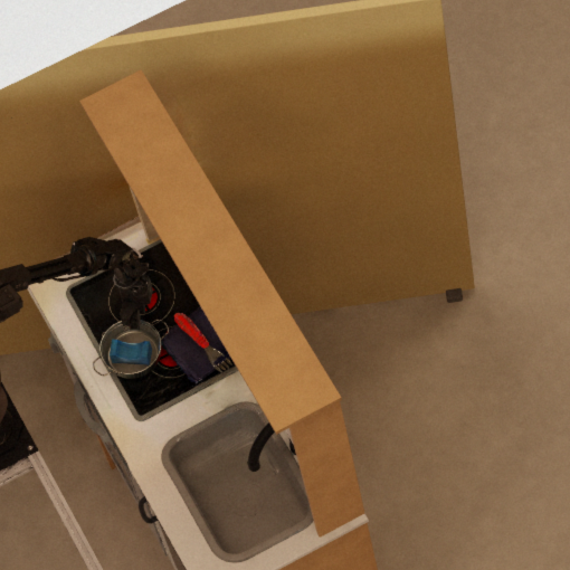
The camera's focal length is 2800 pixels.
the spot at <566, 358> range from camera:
5.2 metres.
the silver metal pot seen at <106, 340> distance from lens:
4.5 metres.
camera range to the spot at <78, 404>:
4.6 metres.
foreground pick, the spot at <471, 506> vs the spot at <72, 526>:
The spot at <72, 526>.
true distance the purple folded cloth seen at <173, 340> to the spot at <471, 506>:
0.8 metres.
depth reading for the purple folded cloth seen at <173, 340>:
4.5 metres.
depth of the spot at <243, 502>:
4.4 metres.
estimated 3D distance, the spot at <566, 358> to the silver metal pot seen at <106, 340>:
1.1 metres.
